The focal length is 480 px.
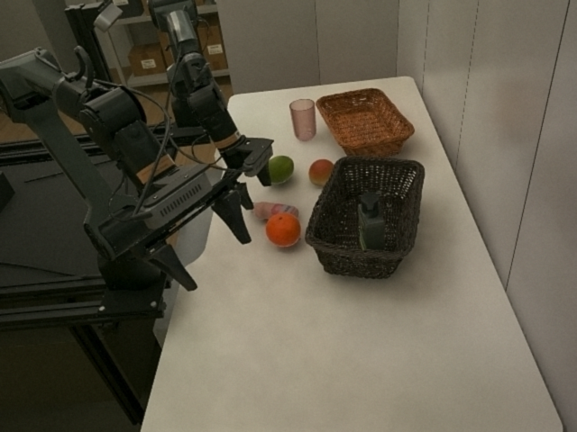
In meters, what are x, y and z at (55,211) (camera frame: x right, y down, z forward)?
(-0.569, -0.010, 1.167)

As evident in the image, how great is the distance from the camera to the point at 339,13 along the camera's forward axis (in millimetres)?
1913

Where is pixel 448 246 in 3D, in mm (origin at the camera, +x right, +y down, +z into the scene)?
(317, 60, 947)

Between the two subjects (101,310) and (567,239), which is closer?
(567,239)

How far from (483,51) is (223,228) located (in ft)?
2.103

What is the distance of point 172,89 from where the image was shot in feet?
4.164

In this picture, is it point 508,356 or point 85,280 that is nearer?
point 508,356

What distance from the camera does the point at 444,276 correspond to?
0.887 meters

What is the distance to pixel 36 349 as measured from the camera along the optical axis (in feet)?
3.889

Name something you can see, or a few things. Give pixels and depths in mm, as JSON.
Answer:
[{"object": "orange fruit", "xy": [281, 227], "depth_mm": 964}, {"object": "dark pump bottle", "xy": [366, 219], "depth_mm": 852}, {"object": "orange-brown wicker basket", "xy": [375, 148], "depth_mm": 1174}, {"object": "dark brown wicker basket", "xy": [318, 226], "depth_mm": 911}, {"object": "clear pinkish cup", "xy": [306, 107], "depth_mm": 1315}]

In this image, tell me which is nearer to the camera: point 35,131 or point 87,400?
point 35,131

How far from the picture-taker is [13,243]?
42.91 inches

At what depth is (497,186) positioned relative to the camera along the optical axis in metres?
0.857

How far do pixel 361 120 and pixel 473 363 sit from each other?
0.783 m

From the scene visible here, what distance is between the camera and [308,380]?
758mm

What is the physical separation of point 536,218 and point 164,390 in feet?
2.065

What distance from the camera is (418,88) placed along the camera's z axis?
1.517 m

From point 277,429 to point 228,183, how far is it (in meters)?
0.368
